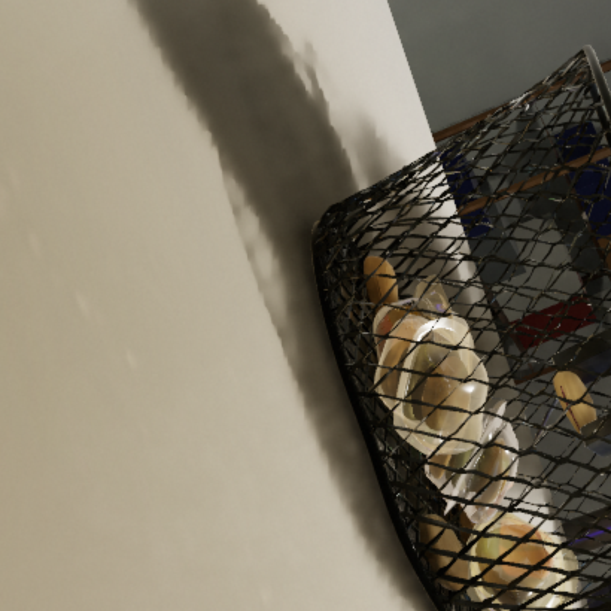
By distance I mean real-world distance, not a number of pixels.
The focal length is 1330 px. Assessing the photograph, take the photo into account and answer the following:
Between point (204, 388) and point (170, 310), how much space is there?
1.8 centimetres

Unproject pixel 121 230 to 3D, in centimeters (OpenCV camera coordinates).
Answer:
(-3.8, -1.6, 28.2)

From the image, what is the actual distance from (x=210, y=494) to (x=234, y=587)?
19mm

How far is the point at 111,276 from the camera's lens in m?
0.267

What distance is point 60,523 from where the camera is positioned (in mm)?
209

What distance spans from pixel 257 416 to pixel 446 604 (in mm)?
124

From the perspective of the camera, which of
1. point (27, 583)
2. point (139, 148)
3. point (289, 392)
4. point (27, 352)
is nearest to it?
point (27, 583)

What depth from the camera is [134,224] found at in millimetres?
291

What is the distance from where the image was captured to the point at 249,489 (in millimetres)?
296

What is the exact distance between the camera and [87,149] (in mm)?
281

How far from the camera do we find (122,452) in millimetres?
241

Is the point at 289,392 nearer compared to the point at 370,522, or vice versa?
the point at 289,392

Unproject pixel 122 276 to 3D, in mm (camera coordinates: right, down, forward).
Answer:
(-37, -6, 273)

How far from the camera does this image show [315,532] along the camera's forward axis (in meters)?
0.330

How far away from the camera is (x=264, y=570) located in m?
0.286

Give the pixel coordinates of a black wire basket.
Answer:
(346, 242)

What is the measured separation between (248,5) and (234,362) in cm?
22.1

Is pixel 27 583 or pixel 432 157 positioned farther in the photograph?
pixel 432 157
